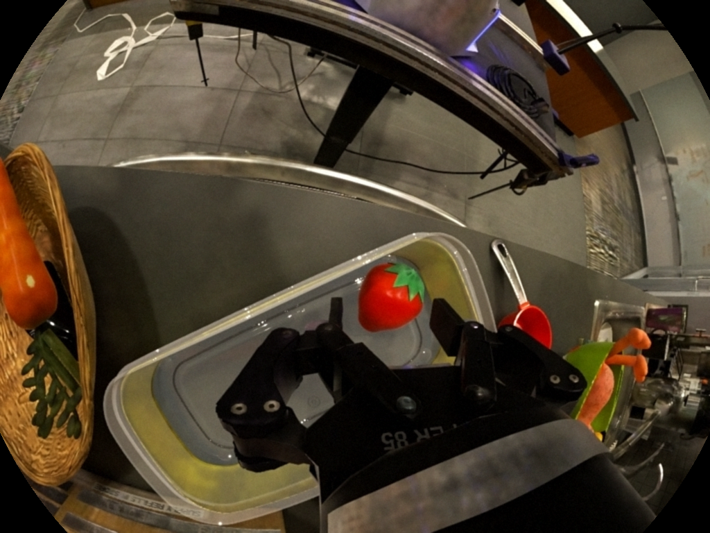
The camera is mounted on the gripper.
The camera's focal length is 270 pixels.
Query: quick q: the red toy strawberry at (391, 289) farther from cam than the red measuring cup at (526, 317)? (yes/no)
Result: No.
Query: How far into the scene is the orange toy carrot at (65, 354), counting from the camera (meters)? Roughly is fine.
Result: The orange toy carrot at (65, 354) sits about 0.09 m away.
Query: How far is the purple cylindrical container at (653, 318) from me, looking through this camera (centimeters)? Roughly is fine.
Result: Depth: 48 cm.
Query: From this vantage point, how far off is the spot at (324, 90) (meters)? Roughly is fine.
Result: Roughly 1.09 m from the viewpoint.
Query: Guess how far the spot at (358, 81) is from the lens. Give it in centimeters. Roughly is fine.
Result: Maybe 40 cm.
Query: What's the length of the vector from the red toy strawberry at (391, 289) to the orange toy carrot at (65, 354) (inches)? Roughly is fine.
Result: That's roughly 8 in.
